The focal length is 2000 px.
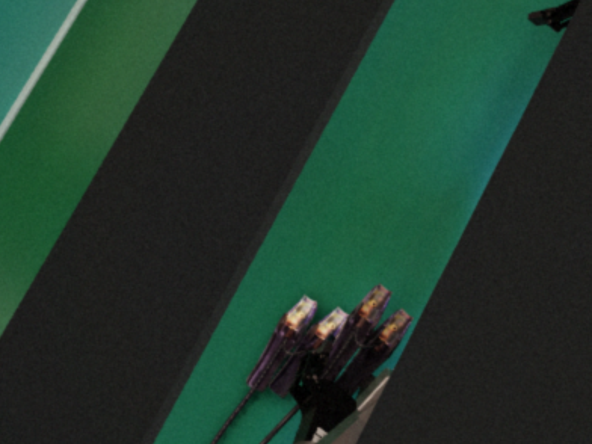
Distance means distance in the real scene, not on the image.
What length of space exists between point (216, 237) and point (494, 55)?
1.540 meters

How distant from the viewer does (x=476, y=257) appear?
76.4 centimetres

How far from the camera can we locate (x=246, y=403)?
2.152 m

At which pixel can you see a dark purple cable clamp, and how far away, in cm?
(286, 342), 216.2 cm

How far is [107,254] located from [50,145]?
1494 millimetres

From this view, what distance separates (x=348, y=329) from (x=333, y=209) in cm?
23.4

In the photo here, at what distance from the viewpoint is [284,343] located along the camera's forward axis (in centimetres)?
216.1

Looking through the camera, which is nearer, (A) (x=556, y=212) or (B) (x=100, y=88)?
(A) (x=556, y=212)

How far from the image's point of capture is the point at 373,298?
2050 millimetres

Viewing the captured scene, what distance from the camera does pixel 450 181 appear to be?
224.7 centimetres

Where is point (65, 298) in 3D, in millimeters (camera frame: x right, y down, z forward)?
(-91, 30, 795)

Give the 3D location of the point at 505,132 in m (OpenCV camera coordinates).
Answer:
(0.237, -0.102, 2.269)

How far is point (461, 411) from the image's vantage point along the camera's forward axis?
740 mm

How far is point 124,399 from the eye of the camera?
0.777 meters

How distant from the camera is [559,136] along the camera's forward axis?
0.783 metres

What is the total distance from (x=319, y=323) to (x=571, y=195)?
1.401 meters
